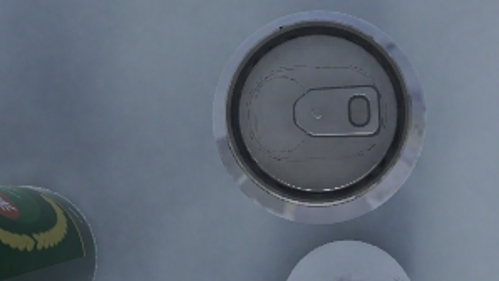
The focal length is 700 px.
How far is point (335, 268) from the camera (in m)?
0.248
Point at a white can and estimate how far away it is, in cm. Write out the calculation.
Position in the image: (324, 158)
Edge pixels: (243, 41), (395, 193)
Size in pixels = √((395 - 243)² + (193 - 41)²) = 215 px
Actual size ≈ 6.5 cm
Depth = focal length · actual size / size in pixels = 700 · 6.5 / 215 = 21.2 cm
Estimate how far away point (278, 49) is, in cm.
20.7
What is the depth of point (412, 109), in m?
0.207
